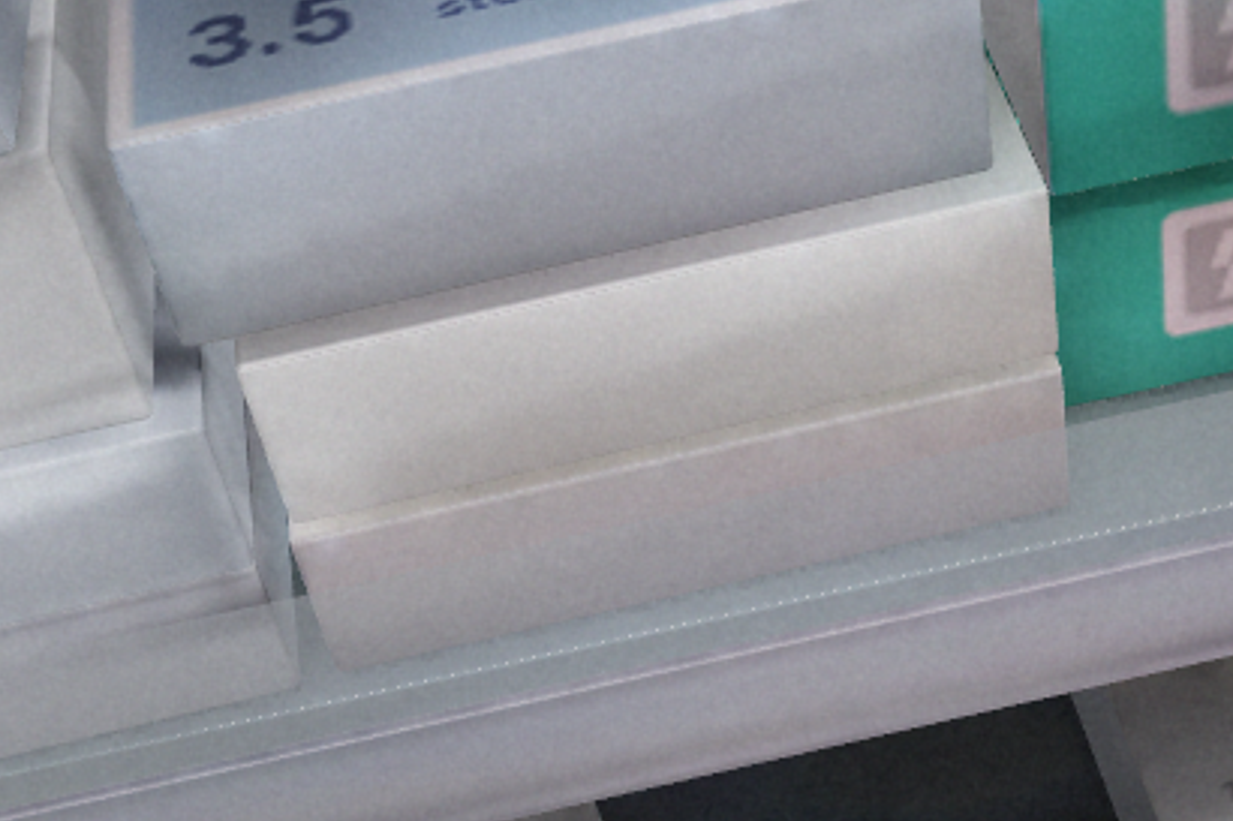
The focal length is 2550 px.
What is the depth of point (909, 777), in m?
0.441
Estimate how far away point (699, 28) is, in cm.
22.5
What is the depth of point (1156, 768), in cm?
36.2
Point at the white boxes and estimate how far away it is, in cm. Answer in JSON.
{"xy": [374, 422], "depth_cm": 24.1}
